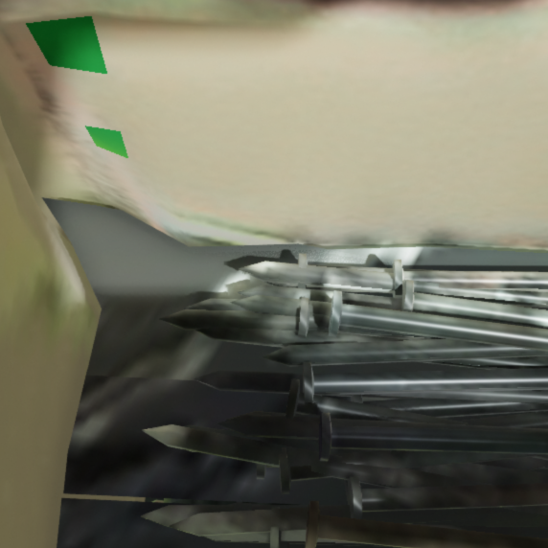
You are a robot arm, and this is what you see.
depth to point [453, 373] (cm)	8
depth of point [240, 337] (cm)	8
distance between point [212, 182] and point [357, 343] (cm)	2
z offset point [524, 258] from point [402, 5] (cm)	3
